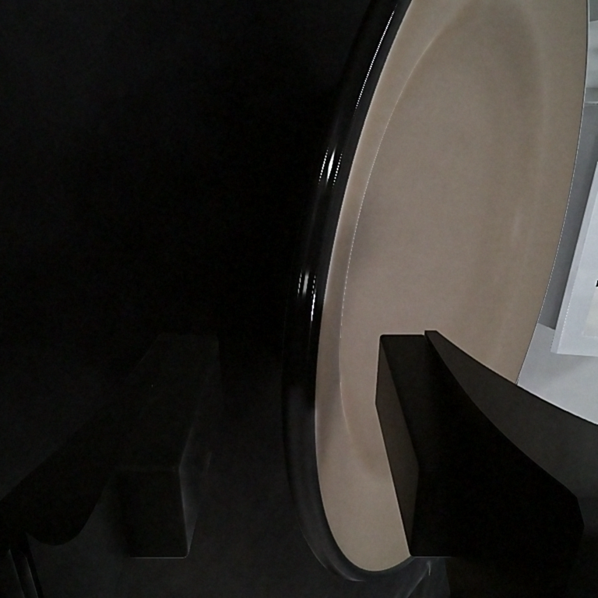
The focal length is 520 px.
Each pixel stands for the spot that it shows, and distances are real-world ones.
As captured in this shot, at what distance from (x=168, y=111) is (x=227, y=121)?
20 mm

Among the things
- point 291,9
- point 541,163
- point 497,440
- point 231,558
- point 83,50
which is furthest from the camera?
point 541,163

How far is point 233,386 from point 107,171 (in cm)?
8.2

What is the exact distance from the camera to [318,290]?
0.096 m

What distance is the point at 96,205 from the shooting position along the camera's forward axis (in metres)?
0.117

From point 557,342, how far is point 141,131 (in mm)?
286

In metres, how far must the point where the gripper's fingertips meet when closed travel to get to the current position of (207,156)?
0.062

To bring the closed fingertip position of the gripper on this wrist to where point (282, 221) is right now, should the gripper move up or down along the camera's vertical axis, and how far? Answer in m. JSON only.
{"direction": "up", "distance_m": 0.042}

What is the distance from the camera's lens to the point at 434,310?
8.93 inches

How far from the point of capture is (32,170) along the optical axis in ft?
0.340

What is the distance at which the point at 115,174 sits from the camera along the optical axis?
0.119m

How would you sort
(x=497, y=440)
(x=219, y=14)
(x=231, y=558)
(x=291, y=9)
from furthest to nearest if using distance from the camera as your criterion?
(x=231, y=558) → (x=291, y=9) → (x=219, y=14) → (x=497, y=440)

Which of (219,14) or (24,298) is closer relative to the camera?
(24,298)

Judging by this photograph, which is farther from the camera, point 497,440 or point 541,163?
point 541,163

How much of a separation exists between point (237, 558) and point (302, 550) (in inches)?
2.11

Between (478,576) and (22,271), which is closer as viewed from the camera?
(478,576)

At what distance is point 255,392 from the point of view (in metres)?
0.183

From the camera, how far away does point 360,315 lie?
16.9 centimetres

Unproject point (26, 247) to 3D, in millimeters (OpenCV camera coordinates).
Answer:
(-56, -11, 106)

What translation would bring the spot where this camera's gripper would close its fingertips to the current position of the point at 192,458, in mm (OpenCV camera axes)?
(-18, 11, -33)

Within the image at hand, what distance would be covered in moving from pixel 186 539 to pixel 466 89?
0.578ft

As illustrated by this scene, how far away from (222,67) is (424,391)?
0.097 m

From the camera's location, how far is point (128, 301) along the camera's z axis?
13.0cm

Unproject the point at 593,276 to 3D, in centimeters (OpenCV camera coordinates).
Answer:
(17.6, -1.3, 31.1)

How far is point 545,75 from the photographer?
8.39 inches

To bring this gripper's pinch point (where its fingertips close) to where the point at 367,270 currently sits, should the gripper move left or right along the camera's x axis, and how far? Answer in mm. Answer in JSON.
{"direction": "right", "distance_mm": 22}

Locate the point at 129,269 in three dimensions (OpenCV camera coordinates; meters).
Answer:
(-0.042, -0.007, 0.128)
